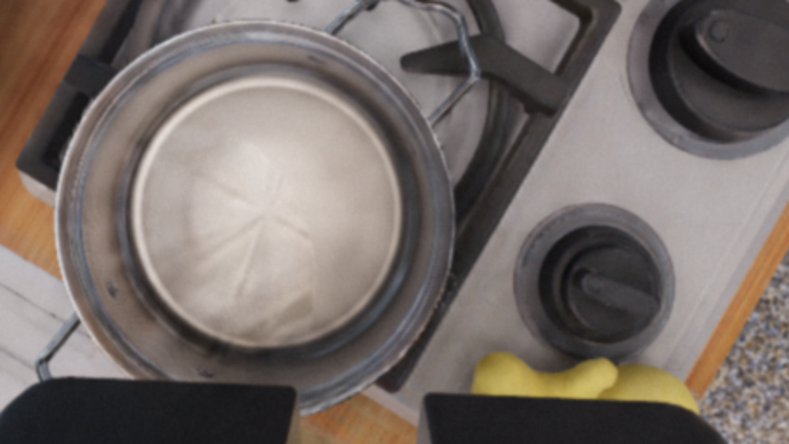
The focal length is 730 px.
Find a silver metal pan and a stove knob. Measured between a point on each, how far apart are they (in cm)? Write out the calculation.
Silver metal pan: at (311, 200), depth: about 20.8 cm
Stove knob: at (727, 66), depth: about 20.5 cm
Gap across the image: about 12.3 cm
Depth gap = 20.8 - 20.5 = 0.3 cm
Total distance = sqrt(gap across the image^2 + depth gap^2) = sqrt(12.3^2 + 0.3^2) = 12.3 cm
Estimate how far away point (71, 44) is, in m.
0.243
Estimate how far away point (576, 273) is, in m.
0.210
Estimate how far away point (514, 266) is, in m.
0.227
